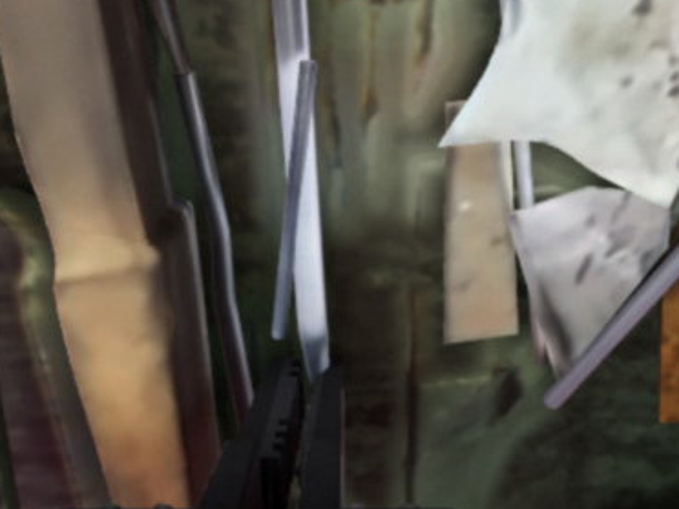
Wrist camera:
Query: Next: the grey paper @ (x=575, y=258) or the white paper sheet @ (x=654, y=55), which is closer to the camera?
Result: The white paper sheet is closest.
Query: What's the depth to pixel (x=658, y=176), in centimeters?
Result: It's about 16.0 centimeters away.
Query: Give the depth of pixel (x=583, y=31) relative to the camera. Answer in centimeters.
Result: It's roughly 14.4 centimeters from the lens.
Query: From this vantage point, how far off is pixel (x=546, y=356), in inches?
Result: 7.3 inches, roughly.
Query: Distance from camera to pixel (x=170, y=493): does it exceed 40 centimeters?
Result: No.
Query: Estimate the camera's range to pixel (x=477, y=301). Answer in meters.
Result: Pixel (x=477, y=301) sits about 0.179 meters away.
